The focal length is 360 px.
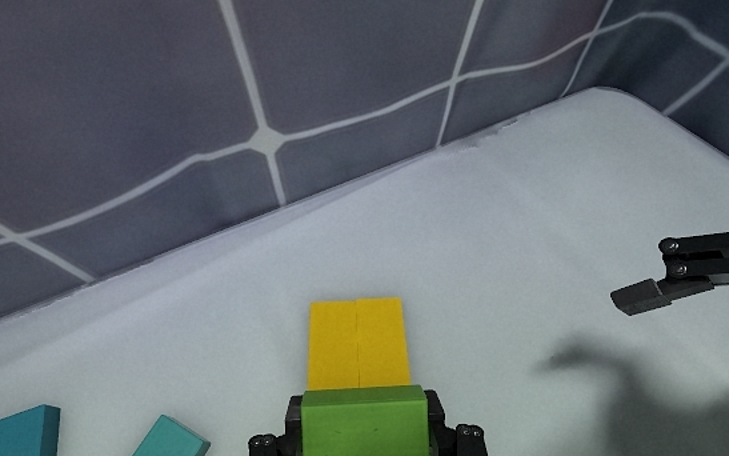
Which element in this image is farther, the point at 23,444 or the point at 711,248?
the point at 23,444

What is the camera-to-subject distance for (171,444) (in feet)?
0.646

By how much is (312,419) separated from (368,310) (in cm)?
8.2

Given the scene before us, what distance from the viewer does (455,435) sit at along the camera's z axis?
0.543ft

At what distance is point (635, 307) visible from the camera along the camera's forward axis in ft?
0.535

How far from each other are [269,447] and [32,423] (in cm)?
15.2

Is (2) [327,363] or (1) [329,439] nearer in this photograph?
(1) [329,439]

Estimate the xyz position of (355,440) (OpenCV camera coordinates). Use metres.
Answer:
(-0.005, 0.100, 0.174)

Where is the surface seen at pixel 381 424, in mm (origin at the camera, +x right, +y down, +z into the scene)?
(8, 93, 174)

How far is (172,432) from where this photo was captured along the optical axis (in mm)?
200

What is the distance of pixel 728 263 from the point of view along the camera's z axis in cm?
14.1

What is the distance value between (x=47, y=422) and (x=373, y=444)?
0.612ft

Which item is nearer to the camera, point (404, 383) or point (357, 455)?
point (357, 455)

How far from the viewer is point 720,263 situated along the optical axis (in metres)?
0.143

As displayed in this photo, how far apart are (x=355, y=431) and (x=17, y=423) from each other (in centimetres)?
19.1

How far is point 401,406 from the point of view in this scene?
175mm

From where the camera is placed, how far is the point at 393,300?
24.6 cm
